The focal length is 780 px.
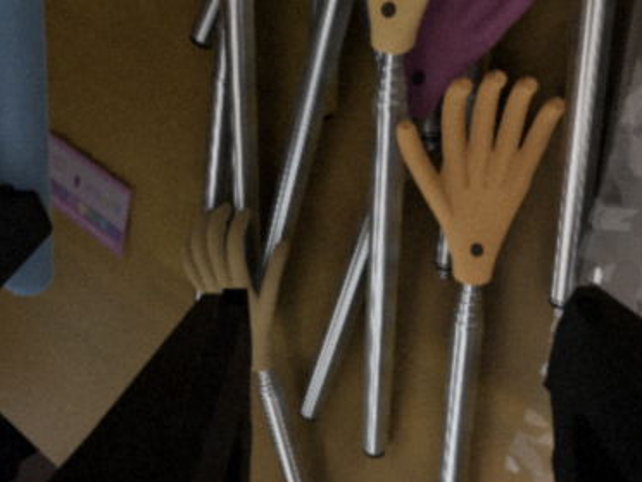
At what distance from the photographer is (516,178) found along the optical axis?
0.216m

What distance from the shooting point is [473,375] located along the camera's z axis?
0.787 ft

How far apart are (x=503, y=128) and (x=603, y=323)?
0.463 feet

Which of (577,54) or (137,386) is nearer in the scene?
(137,386)

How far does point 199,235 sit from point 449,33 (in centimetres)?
11.9

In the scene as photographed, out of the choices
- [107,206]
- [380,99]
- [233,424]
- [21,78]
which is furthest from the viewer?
[107,206]

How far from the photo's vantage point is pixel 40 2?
175 millimetres

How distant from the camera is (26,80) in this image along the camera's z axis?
0.584 ft

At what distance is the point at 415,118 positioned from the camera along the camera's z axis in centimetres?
21.3

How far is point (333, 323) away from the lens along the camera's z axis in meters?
0.266

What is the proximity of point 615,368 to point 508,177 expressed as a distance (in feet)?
0.494

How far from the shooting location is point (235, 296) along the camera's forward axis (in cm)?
8.6

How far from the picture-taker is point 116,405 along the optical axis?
65mm

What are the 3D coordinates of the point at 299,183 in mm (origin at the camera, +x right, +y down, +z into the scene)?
(-7, -19, 252)

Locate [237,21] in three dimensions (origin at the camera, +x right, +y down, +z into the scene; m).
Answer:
(-0.026, -0.067, 0.236)

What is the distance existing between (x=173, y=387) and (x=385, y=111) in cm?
14.7

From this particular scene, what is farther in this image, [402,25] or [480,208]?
[480,208]
